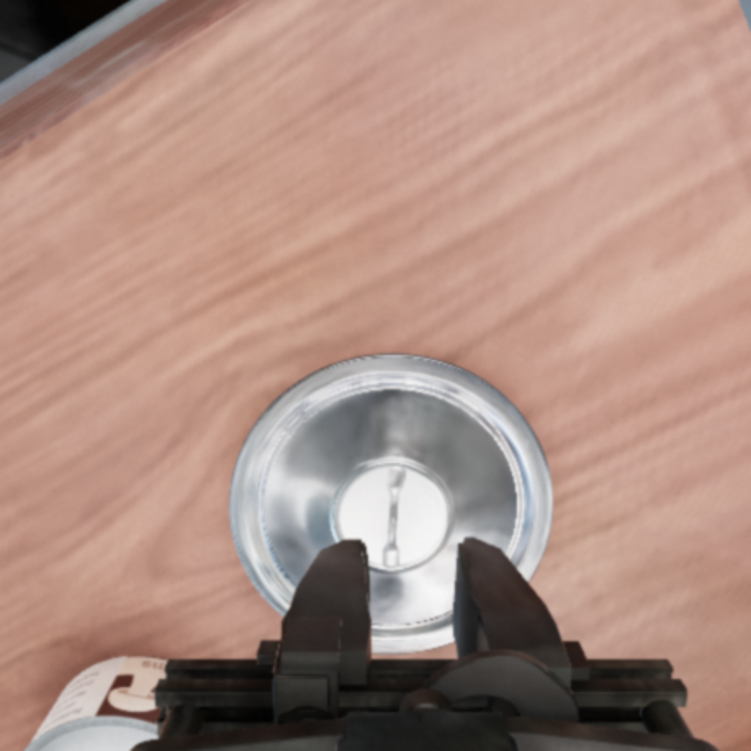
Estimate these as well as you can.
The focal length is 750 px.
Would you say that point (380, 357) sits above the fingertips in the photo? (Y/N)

Y.

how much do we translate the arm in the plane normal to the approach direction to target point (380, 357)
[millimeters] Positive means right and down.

(-7, -49)

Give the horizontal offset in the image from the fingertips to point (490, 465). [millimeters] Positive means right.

26

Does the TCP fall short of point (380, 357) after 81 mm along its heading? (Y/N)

N.

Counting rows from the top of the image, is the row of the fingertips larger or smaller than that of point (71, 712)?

Smaller.

